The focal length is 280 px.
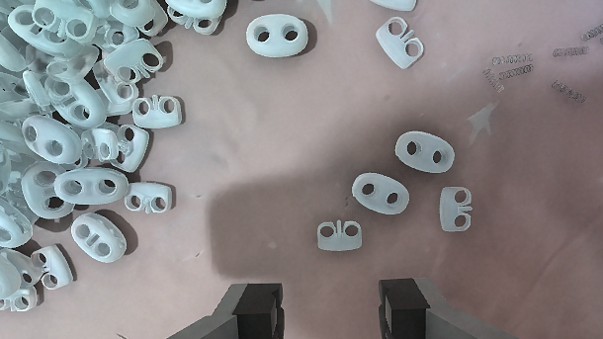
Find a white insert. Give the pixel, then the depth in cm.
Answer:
[343, 240], 11.1 cm

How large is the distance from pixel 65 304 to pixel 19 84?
0.091 meters

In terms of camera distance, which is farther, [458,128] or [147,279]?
[147,279]

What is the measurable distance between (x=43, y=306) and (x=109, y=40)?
0.116 metres

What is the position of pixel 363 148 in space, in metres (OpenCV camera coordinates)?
(0.025, -0.008, 0.109)

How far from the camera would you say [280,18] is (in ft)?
0.326

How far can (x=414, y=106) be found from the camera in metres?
0.105

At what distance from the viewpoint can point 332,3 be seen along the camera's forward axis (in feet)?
0.342

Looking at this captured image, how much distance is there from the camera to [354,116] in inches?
4.27

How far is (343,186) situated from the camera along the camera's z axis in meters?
0.112

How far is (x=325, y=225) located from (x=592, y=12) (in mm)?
127

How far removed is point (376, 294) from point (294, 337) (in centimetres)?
4.0

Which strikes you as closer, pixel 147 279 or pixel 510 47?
pixel 510 47

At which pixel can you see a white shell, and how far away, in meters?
(380, 186), 0.102 meters

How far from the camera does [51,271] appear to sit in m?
0.125

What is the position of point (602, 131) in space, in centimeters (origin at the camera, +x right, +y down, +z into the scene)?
(11.7, -1.5, 9.9)

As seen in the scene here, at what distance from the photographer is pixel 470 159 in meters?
0.104

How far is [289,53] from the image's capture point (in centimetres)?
10.3
